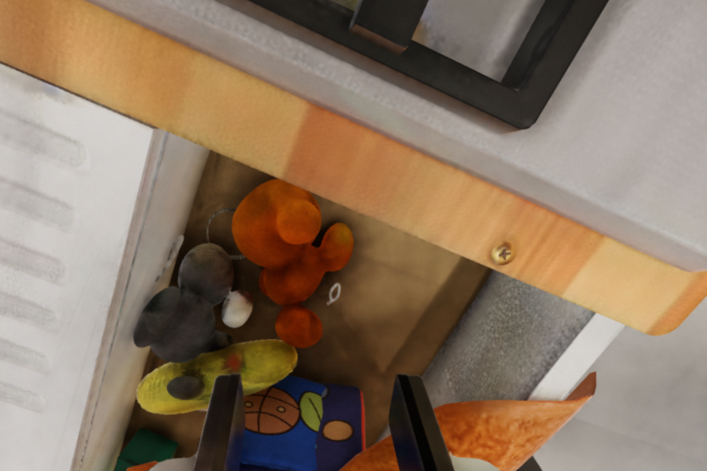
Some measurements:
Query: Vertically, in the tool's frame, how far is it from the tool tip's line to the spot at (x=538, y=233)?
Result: Up 0.048 m.
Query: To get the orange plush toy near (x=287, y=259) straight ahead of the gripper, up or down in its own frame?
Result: Up.
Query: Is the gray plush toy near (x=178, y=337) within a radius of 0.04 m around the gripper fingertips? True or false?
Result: False.
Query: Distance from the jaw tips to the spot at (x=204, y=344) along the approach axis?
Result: 0.062 m.
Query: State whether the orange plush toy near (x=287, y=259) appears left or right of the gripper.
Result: Left.
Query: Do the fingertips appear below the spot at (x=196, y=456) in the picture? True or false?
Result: False.
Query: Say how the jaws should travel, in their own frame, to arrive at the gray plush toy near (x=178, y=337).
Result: Left 0.060 m, then down 0.021 m, then forward 0.055 m.
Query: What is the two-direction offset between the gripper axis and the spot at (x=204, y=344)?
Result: Left 0.051 m, then down 0.030 m.
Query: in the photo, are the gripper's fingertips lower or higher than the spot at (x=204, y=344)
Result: Lower.
